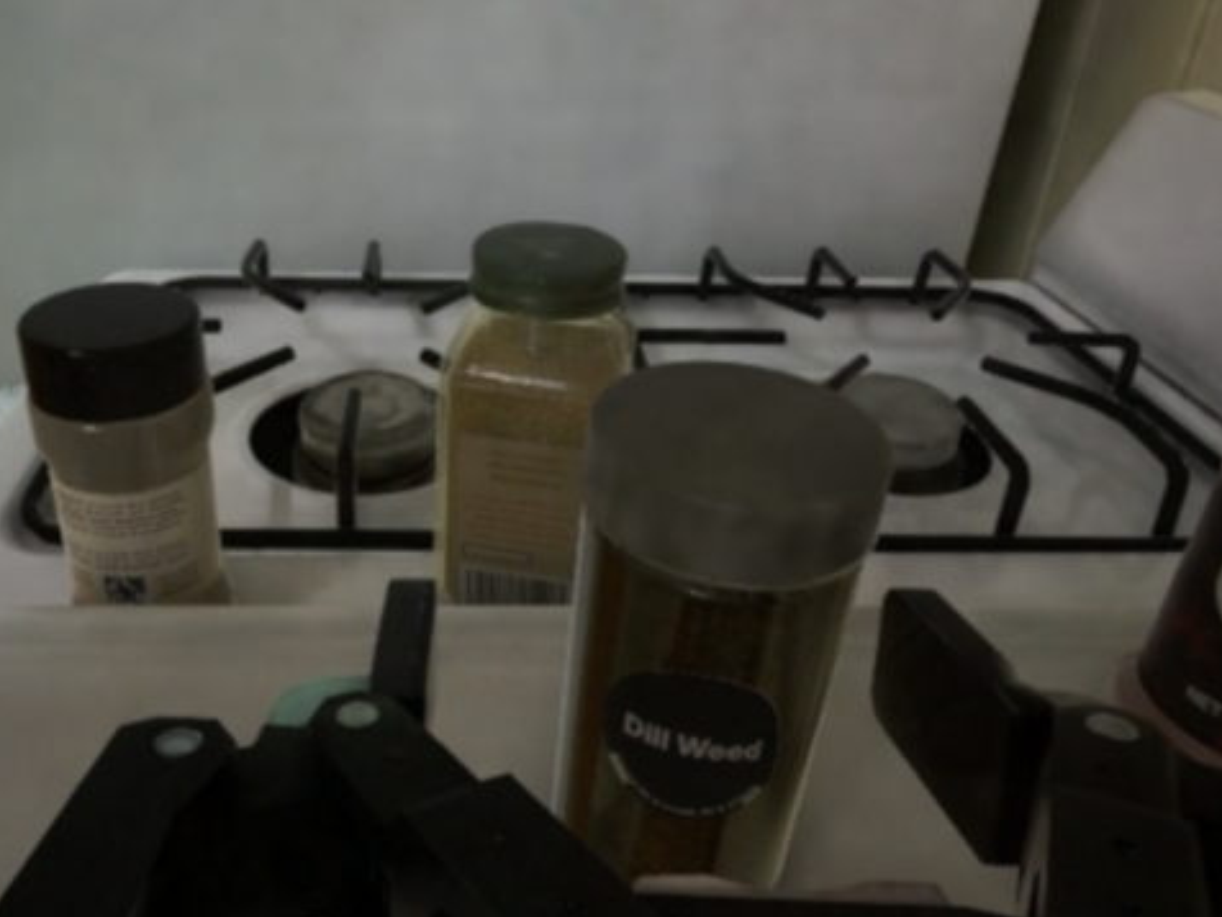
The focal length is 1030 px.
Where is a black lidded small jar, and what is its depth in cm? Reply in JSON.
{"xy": [116, 499], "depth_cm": 25.8}
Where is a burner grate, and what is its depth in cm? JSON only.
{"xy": [1076, 350], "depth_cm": 49.6}
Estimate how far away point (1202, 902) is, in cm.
8.4
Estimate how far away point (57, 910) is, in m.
0.084
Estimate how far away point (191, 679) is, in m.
0.232
